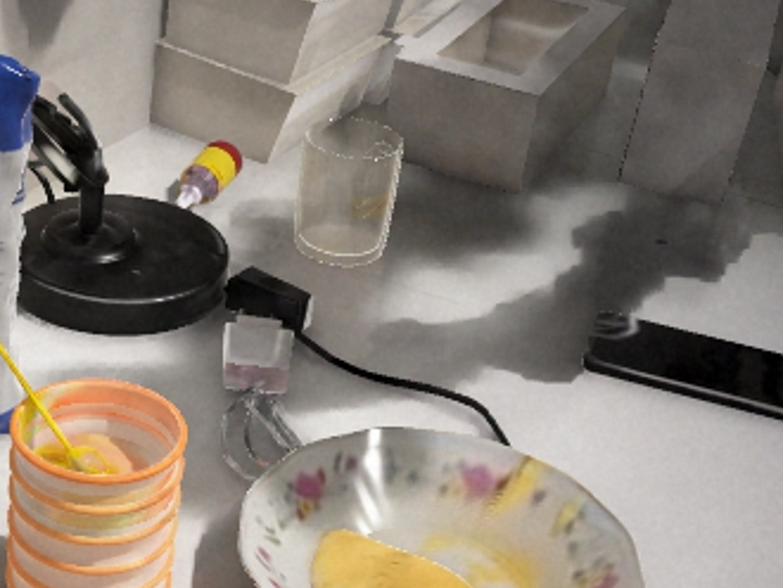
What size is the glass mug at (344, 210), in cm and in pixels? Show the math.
Physical size ≈ 10.9 cm
Edges: (339, 265), (355, 118)
Apparent size = √((355 − 339)² + (265 − 118)²) = 148 px
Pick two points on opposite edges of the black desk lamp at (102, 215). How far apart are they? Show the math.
Physical size ≈ 13.0 cm
Edges: (28, 209), (213, 225)
Apparent size = √((213 − 28)² + (225 − 209)²) = 186 px
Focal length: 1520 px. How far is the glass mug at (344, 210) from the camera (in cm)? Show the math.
Depth = focal length × physical size ÷ apparent size = 1520 × 10.9 ÷ 148 = 111.9 cm
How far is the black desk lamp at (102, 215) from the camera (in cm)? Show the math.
Depth = focal length × physical size ÷ apparent size = 1520 × 13.0 ÷ 186 = 106.2 cm
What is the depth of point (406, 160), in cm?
124.7
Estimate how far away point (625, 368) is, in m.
0.994
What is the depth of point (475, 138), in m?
1.209
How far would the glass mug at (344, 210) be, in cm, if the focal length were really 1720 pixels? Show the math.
Depth = focal length × physical size ÷ apparent size = 1720 × 10.9 ÷ 148 = 126.7 cm
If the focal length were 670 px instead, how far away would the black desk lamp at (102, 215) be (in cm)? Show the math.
Depth = focal length × physical size ÷ apparent size = 670 × 13.0 ÷ 186 = 46.8 cm
